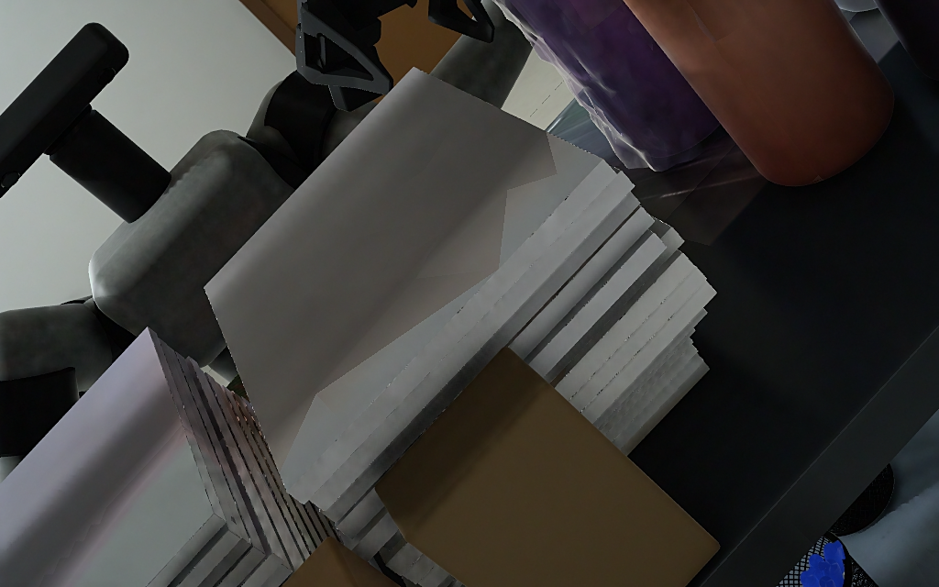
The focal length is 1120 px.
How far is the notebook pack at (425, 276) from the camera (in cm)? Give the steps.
Real span ≈ 16.7 cm
Edges: (267, 443), (558, 137)
Apparent span = √((558 − 267)² + (443 − 137)²) = 422 px
Depth = focal length × real span / apparent span = 1120 × 16.7 / 422 = 44.3 cm
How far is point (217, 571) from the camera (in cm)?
46.5
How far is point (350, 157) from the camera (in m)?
0.590
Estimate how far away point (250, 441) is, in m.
0.619
